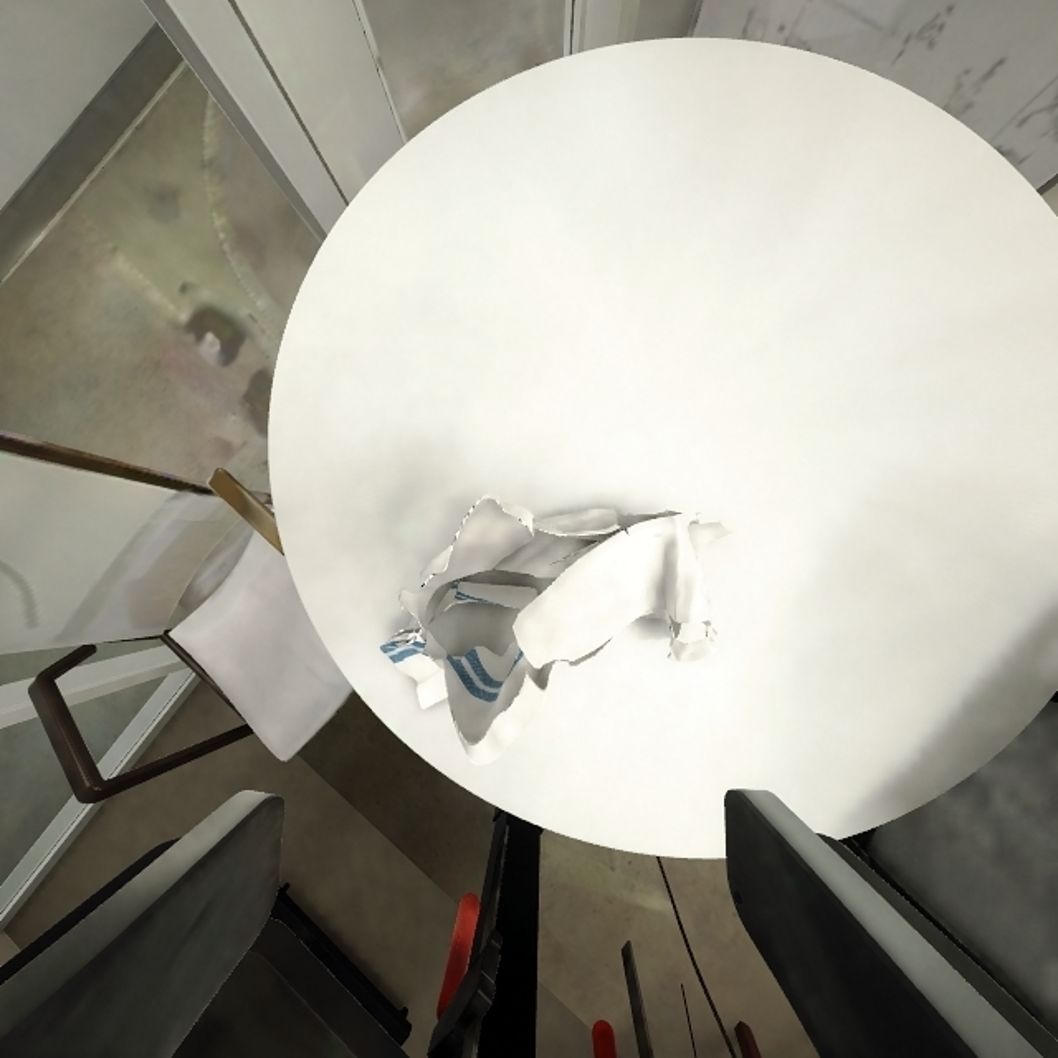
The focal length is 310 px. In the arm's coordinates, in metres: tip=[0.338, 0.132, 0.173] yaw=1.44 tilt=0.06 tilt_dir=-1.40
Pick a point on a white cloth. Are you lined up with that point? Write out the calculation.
White cloth: pixel (653, 572)
Going straight down, the gripper lands at: (532, 637)
Error right in the image ~ 0.093 m
Error up in the image ~ 0.032 m
Image right, in the arm's axes = (cos(yaw), sin(yaw)) = (cos(1.44), sin(1.44)) = (0.130, 0.991)
Image up, in the arm's axes = (-sin(yaw), cos(yaw)) = (-0.991, 0.130)
Move = error right * image right + error up * image up = 0.093 * (0.130, 0.991) + 0.032 * (-0.991, 0.130) = (-0.020, 0.096) m
Target = tip + move = (0.338, 0.132) + (-0.020, 0.096) = (0.318, 0.228) m
Length of the move = sqrt((-0.020)**2 + 0.096**2) = 0.098 m
Lined up (within 0.02 m)? 0.098 >= 0.02, so no
